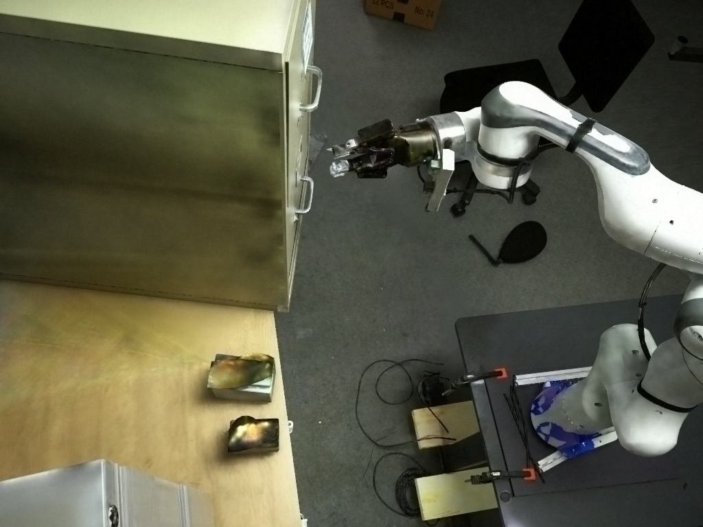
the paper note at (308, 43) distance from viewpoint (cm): 77.5
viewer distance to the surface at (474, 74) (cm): 229.5
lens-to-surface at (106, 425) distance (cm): 108.9
